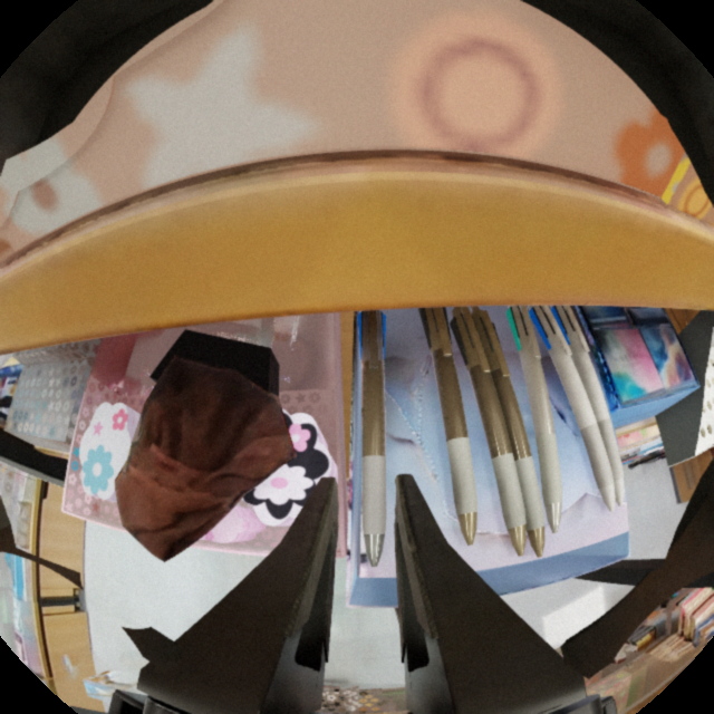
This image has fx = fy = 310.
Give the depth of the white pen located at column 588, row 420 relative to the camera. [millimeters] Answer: Approximately 134 millimetres
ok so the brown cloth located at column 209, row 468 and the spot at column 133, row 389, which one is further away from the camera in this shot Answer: The spot at column 133, row 389
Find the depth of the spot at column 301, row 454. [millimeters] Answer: Approximately 186 millimetres
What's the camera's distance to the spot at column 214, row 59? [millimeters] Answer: Approximately 18 millimetres
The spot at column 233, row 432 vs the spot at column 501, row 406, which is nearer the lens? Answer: The spot at column 501, row 406
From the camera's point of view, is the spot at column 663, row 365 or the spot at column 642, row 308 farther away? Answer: The spot at column 642, row 308
